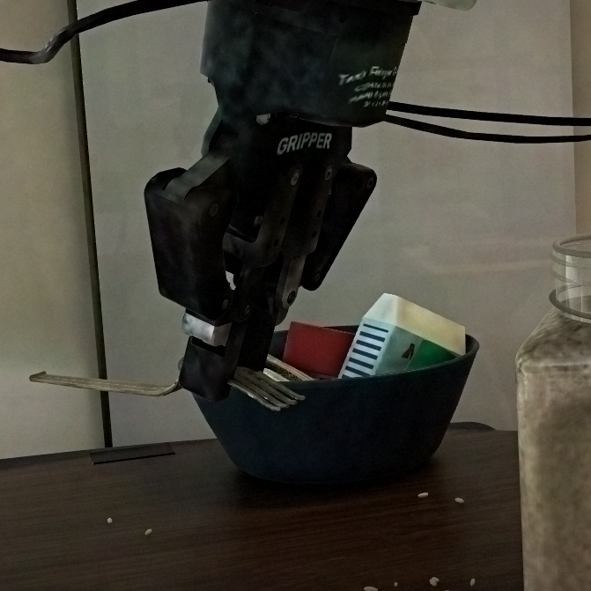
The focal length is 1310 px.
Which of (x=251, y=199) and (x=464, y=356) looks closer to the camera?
(x=251, y=199)

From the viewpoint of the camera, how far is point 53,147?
2.09 metres

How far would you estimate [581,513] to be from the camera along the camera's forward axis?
1.505ft

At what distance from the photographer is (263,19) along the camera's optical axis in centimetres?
47.2

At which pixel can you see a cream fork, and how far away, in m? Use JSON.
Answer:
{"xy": [161, 390], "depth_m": 0.563}

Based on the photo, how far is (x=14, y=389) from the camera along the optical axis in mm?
2138

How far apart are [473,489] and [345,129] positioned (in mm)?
247

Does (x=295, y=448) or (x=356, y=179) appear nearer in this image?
(x=356, y=179)

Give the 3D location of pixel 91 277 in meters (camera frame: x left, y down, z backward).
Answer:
(0.326, -0.030, -2.100)

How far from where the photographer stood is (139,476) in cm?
77.0

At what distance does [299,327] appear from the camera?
2.672ft

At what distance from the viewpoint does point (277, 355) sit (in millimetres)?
842

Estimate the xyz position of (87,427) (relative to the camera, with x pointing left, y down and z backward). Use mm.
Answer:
(341, 217, -2157)

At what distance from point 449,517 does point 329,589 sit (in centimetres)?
10.8

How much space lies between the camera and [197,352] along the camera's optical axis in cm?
53.9

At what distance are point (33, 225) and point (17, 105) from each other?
7.56 inches

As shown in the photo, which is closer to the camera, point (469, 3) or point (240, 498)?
point (469, 3)

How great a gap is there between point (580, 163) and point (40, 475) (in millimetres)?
1556
